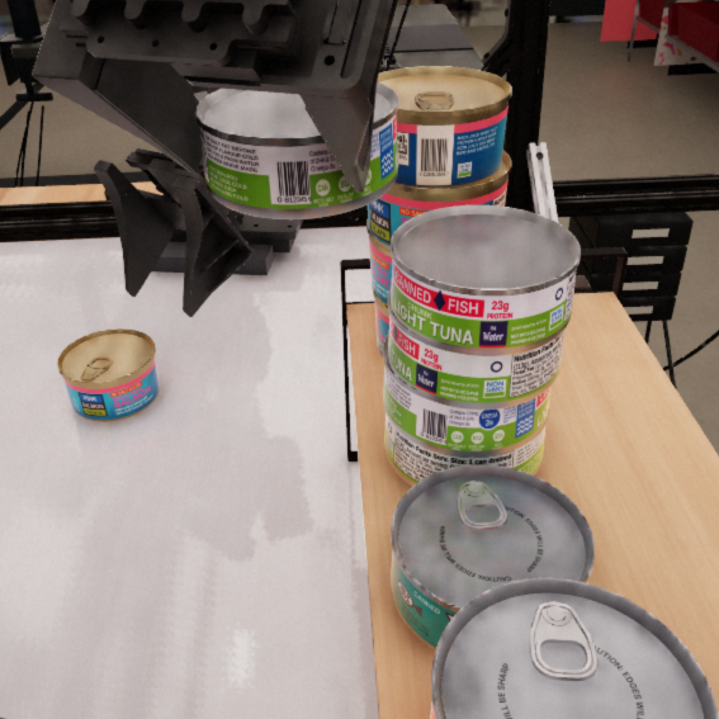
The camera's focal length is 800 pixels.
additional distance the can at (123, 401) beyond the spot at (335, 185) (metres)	0.378
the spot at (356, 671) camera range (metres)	0.499
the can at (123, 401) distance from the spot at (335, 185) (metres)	0.438
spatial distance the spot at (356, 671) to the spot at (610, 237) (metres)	0.702
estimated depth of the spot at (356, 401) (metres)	0.477
